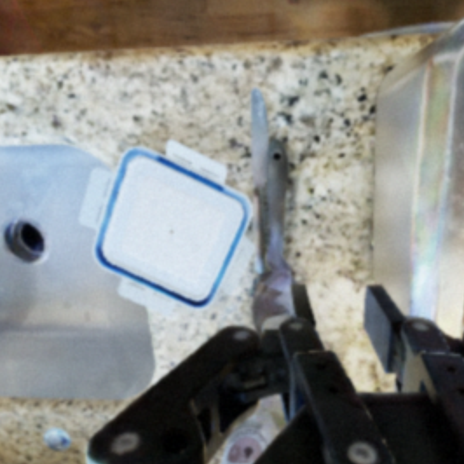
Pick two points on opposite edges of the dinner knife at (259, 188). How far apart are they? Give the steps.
Actual span ≈ 21.7 cm
Edges: (259, 88), (259, 273)
Apparent span = 273 - 88 = 185 px
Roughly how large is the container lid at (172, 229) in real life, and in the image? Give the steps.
Actual span ≈ 21.1 cm
Edges: (126, 150), (212, 299)
Apparent span = sqrt((212 - 126)^2 + (299 - 150)^2) = 172 px
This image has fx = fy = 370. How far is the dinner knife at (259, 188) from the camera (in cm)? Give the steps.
Distance = focal length * actual span / apparent span = 370 * 21.7 / 185 = 43.4 cm
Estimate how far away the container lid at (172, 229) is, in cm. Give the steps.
Distance = focal length * actual span / apparent span = 370 * 21.1 / 172 = 45.4 cm
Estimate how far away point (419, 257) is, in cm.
25.9
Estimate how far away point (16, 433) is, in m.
0.597
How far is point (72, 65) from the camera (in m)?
0.420
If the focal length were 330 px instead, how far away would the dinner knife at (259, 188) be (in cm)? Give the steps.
Distance = focal length * actual span / apparent span = 330 * 21.7 / 185 = 38.7 cm
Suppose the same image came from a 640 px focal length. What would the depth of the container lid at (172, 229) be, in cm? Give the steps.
Distance = focal length * actual span / apparent span = 640 * 21.1 / 172 = 78.5 cm
